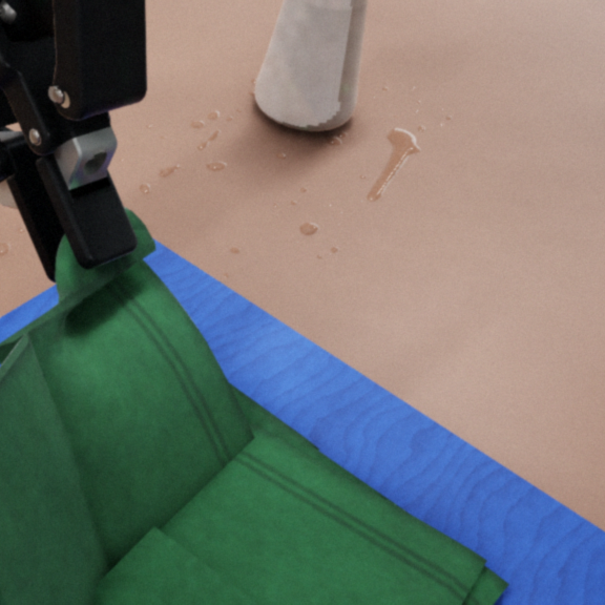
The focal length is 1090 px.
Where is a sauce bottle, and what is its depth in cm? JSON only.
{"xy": [311, 64], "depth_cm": 70.7}
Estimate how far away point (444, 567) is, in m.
0.341
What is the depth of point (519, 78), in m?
0.825
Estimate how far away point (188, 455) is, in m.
0.353
